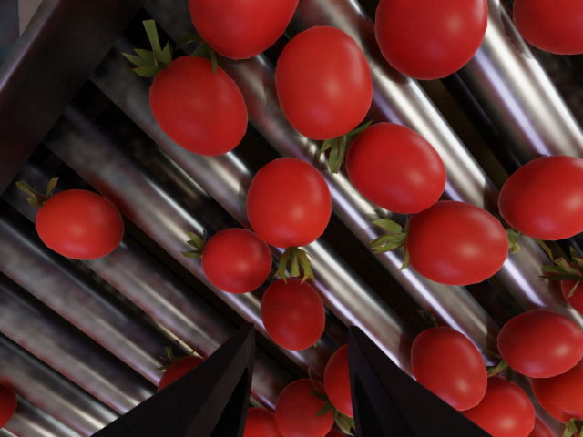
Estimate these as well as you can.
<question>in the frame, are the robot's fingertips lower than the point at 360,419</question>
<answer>No</answer>
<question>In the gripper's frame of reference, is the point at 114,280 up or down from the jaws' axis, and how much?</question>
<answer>Up: 1.1 centimetres</answer>
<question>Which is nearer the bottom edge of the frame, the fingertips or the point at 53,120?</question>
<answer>The fingertips</answer>
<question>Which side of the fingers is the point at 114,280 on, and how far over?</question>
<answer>Left: 7.9 centimetres</answer>
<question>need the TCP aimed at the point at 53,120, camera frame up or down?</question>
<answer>Up</answer>
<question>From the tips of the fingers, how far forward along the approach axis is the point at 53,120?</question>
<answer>0.9 centimetres</answer>
